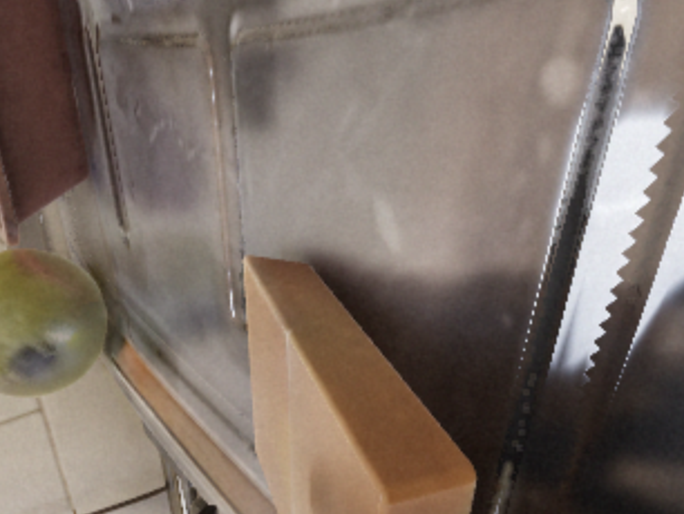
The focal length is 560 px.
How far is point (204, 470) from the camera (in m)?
0.297
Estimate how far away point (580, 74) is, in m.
0.093
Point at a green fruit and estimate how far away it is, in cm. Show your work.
Pixel: (23, 307)
Edge pixels: (26, 248), (26, 397)
Size in pixels = 397 - 248 = 149 px
Actual size ≈ 10.0 cm
Distance from the camera = focal length × actual size / size in pixels = 560 × 10.0 / 149 = 37.6 cm
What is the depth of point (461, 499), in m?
0.097
